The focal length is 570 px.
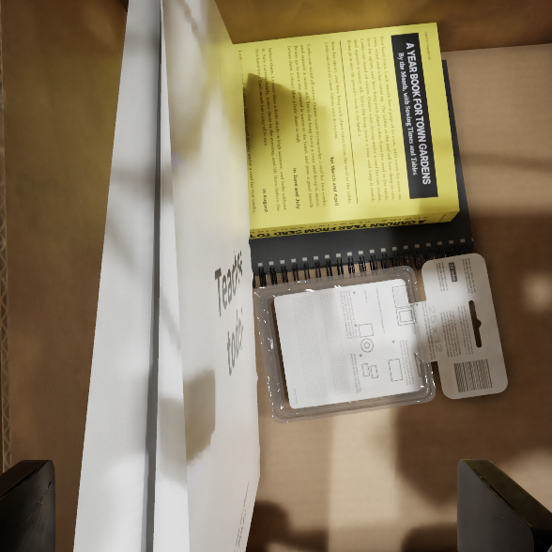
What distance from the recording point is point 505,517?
0.307 feet

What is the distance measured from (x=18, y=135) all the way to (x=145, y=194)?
0.060m

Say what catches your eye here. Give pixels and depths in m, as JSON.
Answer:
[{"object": "blister pack", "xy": [363, 329], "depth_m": 0.415}, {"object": "yellow book", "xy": [329, 111], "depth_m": 0.409}, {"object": "white sign", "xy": [195, 393], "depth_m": 0.198}]

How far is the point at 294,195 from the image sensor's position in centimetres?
40.6

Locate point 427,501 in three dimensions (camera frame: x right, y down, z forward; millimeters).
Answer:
(112, 166, 423)

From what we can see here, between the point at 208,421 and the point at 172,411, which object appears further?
the point at 208,421

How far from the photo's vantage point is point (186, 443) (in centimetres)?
18.9

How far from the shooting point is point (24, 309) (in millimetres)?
203

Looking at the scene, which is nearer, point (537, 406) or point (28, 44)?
point (28, 44)

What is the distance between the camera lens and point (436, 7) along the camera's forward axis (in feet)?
1.288

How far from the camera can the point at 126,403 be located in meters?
0.195

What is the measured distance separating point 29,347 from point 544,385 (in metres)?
0.367

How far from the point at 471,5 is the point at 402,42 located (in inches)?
2.01

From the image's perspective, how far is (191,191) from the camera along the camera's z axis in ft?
0.639

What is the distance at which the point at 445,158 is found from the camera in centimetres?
40.2

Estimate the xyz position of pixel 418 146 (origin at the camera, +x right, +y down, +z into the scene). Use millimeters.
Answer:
(100, -91, 404)

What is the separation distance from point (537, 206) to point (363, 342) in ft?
0.563

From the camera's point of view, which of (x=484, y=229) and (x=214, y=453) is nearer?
(x=214, y=453)
